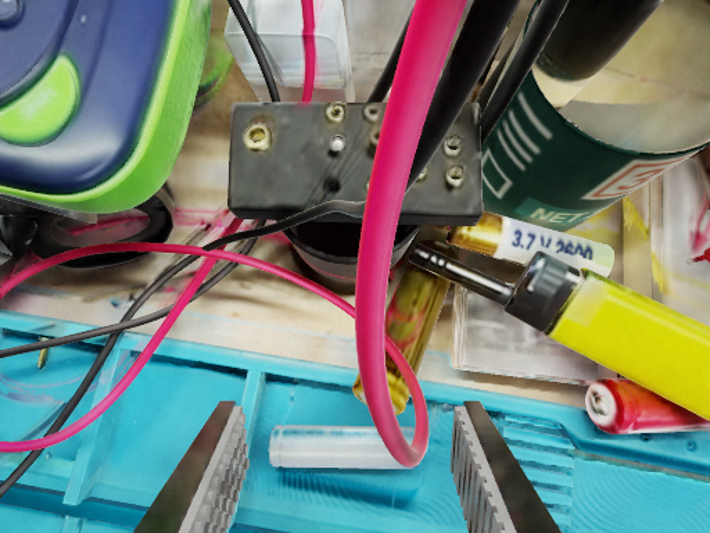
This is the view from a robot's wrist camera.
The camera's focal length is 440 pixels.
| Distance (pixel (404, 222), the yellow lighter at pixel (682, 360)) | 89 mm |
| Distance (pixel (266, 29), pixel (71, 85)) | 53 mm |
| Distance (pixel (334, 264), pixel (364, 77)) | 95 mm |
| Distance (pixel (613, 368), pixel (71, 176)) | 159 mm |
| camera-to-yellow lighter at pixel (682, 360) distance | 124 mm |
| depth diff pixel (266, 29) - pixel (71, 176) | 20 mm |
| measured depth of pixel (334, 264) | 136 mm |
